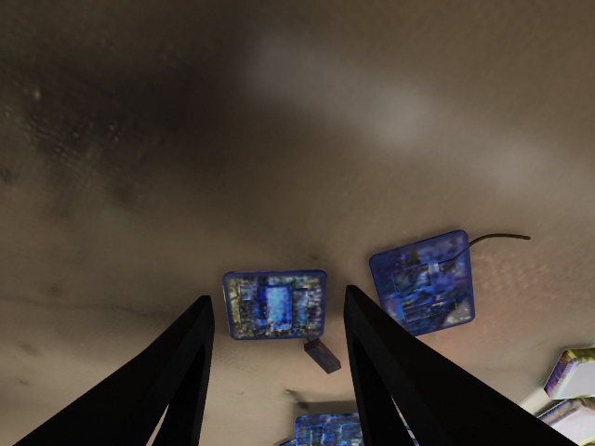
[request] At what distance from the camera does the blue circuit board located at (246, 302) appear, in centimetres? Return JSON.
[reply] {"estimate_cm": 10.8}
[request] Estimate the distance from the camera to the spot at pixel (466, 305). (Unit: centimetres) Return JSON.
[reply] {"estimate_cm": 11.3}
[request] The spot at pixel (307, 288) — depth, in centimetres? Return JSON.
[reply] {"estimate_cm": 10.6}
[request] Do you think the spot at pixel (272, 288) or the spot at pixel (121, 371) is closer to the camera? Return JSON.
[reply] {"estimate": "spot at pixel (121, 371)"}
[request] Which is the far one, the spot at pixel (260, 322) or the spot at pixel (384, 324)? Return JSON.
[reply] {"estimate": "spot at pixel (260, 322)"}
[request] What distance is the spot at pixel (255, 281) from the camera at, in centimetres? Return JSON.
[reply] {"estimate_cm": 10.3}
